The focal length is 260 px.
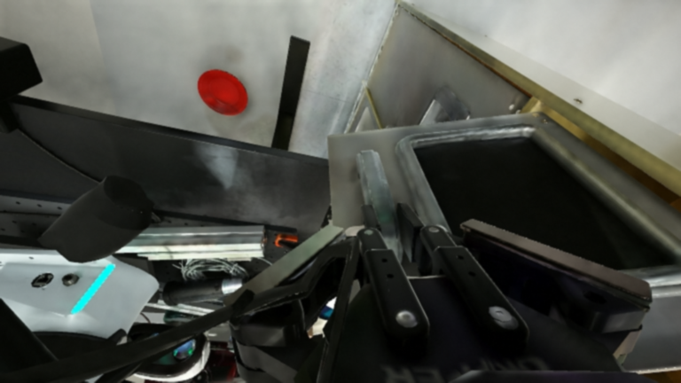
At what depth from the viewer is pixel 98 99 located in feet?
3.229

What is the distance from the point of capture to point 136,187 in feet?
0.238

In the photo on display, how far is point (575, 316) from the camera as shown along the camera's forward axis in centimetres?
8.0

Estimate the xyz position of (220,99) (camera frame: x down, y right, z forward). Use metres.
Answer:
(-0.355, -0.465, 0.994)

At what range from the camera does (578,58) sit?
994 millimetres

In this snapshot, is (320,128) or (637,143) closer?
(637,143)

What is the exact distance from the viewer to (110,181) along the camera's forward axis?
0.218 ft

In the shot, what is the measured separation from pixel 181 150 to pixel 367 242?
34.0 cm

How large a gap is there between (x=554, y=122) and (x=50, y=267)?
28.03 inches

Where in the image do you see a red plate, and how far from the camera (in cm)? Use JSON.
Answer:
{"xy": [215, 94], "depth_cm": 97.8}

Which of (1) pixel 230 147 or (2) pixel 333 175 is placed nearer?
(2) pixel 333 175

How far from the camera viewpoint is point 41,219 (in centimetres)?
40.7

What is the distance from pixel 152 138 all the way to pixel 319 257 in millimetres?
367

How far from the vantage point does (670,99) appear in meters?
1.146

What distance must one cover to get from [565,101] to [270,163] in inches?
14.00

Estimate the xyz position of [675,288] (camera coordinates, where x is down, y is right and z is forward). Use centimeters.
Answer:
(5.3, 18.4, 14.1)

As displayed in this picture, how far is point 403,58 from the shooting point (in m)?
0.683

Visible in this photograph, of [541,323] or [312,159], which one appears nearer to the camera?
[541,323]
